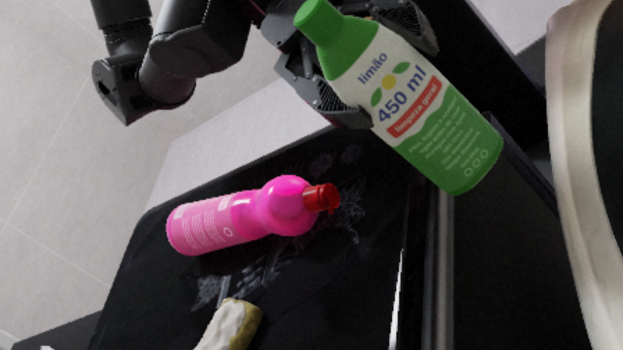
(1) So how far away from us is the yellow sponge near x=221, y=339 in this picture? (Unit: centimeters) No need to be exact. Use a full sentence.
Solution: The camera's distance to the yellow sponge near x=221, y=339 comes out to 72 cm.
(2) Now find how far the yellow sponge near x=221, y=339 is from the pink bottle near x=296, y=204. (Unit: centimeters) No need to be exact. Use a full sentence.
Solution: The real-world distance between the pink bottle near x=296, y=204 and the yellow sponge near x=221, y=339 is approximately 16 cm.
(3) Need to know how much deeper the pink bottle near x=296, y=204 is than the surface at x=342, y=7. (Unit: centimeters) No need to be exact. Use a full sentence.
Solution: The distance from the camera to the pink bottle near x=296, y=204 minus the distance to the surface at x=342, y=7 comes out to 14 cm.
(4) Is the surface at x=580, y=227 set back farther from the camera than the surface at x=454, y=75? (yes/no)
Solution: no
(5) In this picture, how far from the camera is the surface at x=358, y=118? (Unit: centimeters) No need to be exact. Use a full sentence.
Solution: The z-distance from the camera to the surface at x=358, y=118 is 54 cm.
